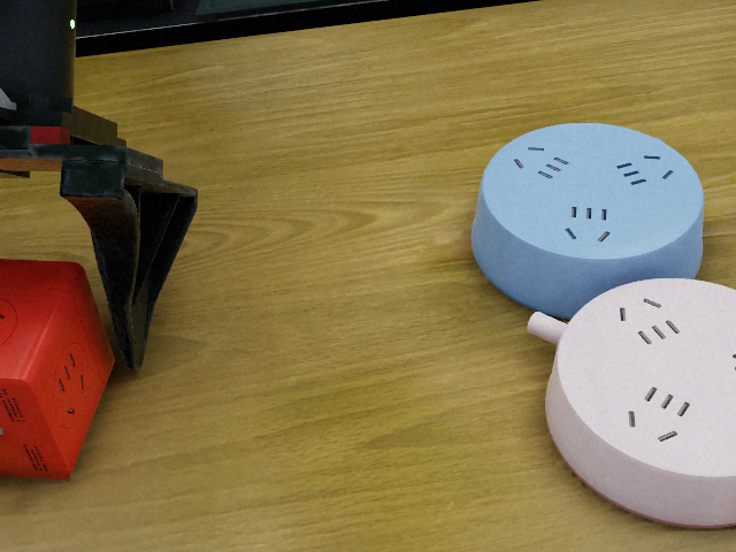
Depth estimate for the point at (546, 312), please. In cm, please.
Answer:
44.8 cm
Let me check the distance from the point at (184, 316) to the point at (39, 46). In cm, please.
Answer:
13.9 cm
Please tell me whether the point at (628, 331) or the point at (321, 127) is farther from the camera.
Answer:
The point at (321, 127)
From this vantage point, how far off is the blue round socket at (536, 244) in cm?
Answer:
43.3 cm
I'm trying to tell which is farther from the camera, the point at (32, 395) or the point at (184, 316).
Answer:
The point at (184, 316)
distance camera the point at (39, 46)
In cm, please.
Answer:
37.5 cm
